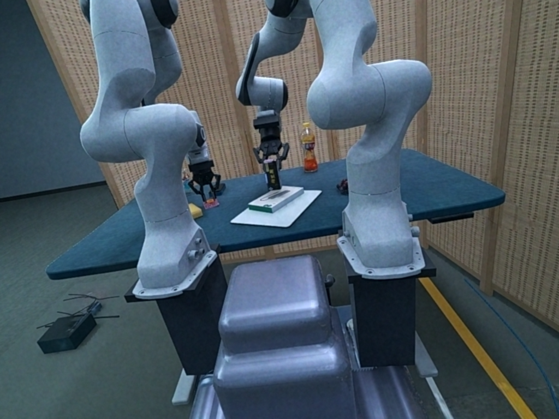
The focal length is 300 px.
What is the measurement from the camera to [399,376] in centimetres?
76.2

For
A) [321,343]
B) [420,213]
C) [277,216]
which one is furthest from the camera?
[277,216]

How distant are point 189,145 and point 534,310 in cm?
153.3

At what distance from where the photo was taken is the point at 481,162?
134.7 cm

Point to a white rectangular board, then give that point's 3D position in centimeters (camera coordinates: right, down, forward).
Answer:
[290,217], at (3.5, 2.5, 94.7)

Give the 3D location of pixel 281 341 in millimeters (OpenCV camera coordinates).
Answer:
(4, 235, 533)

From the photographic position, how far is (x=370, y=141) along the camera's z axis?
615mm

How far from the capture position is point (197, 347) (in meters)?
0.83

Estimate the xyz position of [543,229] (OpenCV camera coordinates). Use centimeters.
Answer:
(102.0, 7.9, 115.2)

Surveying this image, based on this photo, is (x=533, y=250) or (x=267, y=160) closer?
(x=267, y=160)

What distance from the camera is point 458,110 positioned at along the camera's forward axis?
4.617ft

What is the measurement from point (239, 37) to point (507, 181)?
4.719 feet

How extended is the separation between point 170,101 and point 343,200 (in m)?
1.22

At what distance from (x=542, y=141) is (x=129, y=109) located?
4.412ft

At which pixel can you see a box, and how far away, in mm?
(274,172), 1034 mm

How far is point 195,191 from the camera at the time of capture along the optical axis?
116.5 cm

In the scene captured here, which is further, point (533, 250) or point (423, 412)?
point (533, 250)

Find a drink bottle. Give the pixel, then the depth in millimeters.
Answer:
(309,140), 1326 millimeters

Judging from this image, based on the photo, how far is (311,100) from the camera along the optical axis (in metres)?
0.56

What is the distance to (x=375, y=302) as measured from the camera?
2.345 feet
